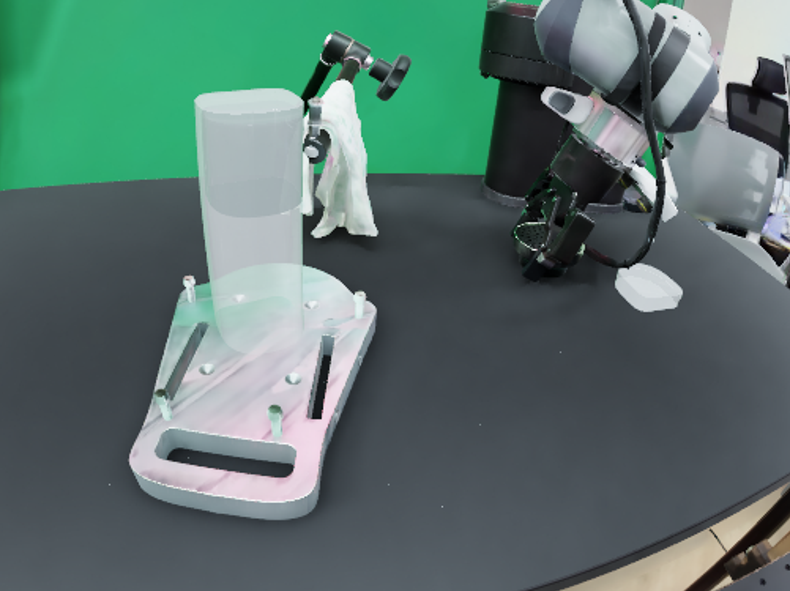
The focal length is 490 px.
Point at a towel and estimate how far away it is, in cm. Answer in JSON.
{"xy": [346, 150], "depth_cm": 51.0}
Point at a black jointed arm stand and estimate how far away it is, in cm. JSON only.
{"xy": [341, 46], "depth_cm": 59.9}
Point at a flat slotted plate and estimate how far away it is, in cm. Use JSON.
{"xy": [194, 390], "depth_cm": 33.5}
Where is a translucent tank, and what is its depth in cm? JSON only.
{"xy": [257, 216], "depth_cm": 32.3}
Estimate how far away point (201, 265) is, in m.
0.528
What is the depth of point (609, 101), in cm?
40.3
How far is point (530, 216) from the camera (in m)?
0.617
